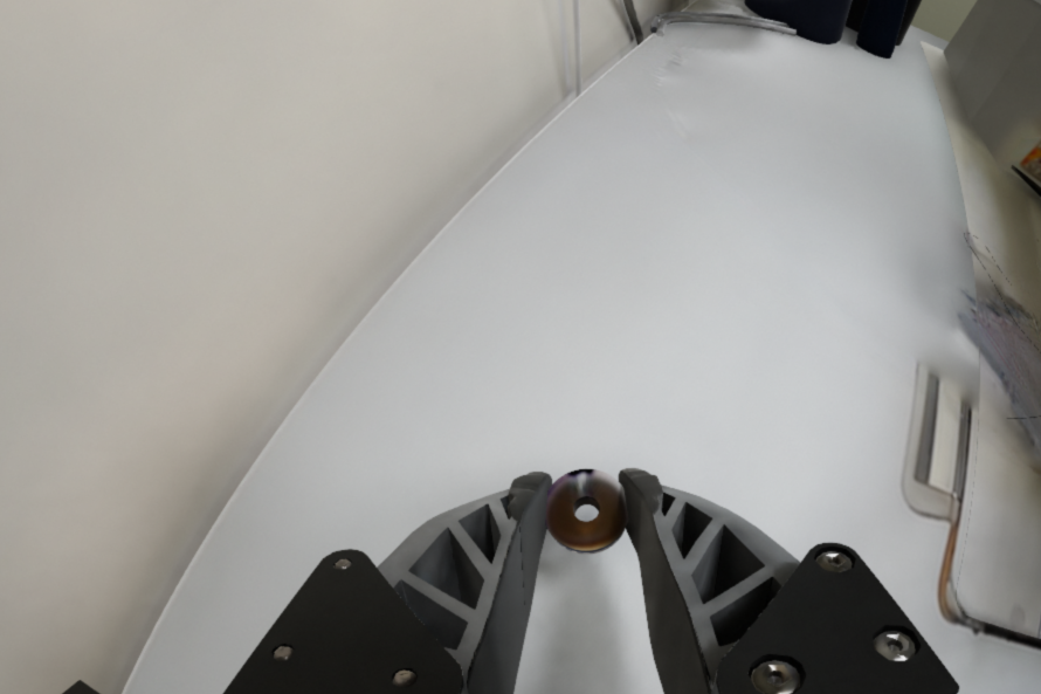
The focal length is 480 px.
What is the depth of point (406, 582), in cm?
6.4
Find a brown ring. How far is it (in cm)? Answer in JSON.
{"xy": [588, 483], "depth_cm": 11.5}
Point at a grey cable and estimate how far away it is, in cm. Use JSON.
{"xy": [629, 9], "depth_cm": 30.3}
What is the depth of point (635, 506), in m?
0.102
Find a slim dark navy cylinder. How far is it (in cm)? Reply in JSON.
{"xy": [883, 4], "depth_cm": 29.4}
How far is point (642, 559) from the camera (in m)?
0.094
